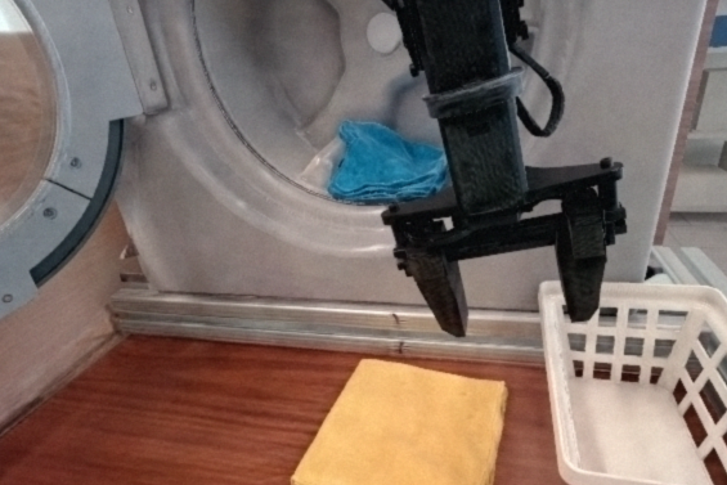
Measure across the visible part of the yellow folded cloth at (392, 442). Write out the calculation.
True size ≈ 10.2 cm
Opposite edges: (319, 429), (495, 460)
Size in the image = √((495 − 319)² + (460 − 429)²) = 179 px
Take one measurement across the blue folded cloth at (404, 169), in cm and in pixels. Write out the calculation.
True size ≈ 7.7 cm
Opposite edges: (343, 157), (444, 177)
Size in the image = √((444 − 343)² + (177 − 157)²) = 103 px
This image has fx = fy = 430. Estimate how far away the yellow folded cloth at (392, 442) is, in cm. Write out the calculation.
Distance from the camera = focal length × true size / size in the image = 430 × 10.2 / 179 = 24.5 cm
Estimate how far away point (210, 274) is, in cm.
34.2
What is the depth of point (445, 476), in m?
0.223
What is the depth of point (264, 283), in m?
0.335
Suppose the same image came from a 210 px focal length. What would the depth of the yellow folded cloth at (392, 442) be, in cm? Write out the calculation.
Distance from the camera = focal length × true size / size in the image = 210 × 10.2 / 179 = 12.0 cm
